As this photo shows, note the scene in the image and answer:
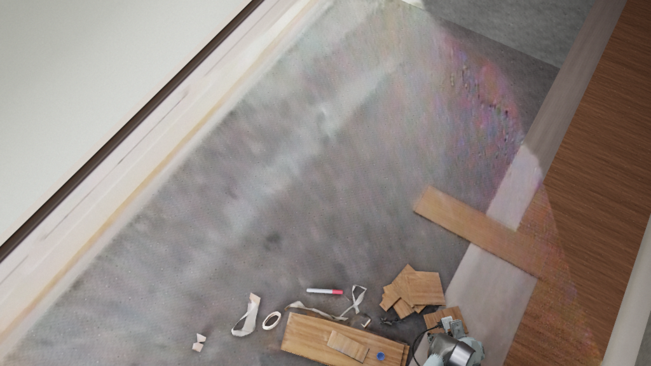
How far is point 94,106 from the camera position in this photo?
1.726 m

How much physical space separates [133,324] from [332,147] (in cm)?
116.2

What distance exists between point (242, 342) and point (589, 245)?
153.7 centimetres

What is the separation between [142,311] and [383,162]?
123.5 cm

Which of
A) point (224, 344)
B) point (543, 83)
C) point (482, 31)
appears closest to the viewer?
point (224, 344)

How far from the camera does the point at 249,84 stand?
2627 millimetres

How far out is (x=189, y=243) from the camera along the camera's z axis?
219.8 cm

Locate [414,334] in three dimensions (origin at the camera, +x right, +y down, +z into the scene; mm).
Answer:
(352, 601, 2032)

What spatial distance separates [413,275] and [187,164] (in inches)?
45.07

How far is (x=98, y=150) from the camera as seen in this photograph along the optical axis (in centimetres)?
185.1

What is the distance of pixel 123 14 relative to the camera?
1.641 m

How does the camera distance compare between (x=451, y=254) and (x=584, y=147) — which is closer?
(x=451, y=254)

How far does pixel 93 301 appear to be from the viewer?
2.060m

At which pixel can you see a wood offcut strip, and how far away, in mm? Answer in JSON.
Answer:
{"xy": [351, 351], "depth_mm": 1958}

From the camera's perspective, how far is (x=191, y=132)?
2.355m

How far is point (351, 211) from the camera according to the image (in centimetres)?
229.5

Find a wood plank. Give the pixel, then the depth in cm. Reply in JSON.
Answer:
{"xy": [465, 215], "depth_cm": 229.8}

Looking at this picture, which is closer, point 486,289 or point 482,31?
point 486,289

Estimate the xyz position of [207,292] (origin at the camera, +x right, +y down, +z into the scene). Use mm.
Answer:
(-481, 448, 2092)
